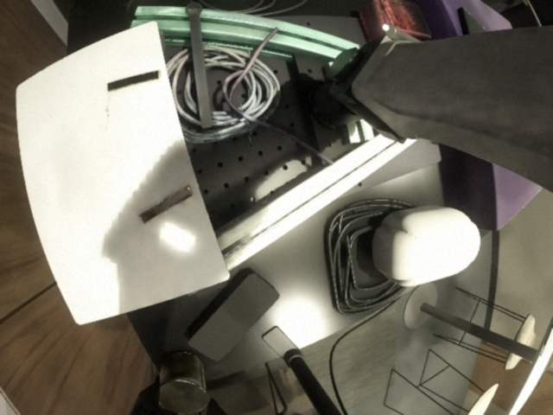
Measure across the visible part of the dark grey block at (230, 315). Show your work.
Real span ≈ 5.5 cm
Endpoints: (215, 301), (248, 331)
Span in pixels = √((248 - 215)² + (331 - 301)²) = 45 px
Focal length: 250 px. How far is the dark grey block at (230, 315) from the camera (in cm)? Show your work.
Depth = focal length × real span / span in pixels = 250 × 5.5 / 45 = 30.6 cm
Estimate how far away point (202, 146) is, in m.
0.284
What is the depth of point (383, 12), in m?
0.282
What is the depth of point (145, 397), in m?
0.170
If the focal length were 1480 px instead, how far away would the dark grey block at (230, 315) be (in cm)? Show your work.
Depth = focal length × real span / span in pixels = 1480 × 5.5 / 45 = 180.9 cm
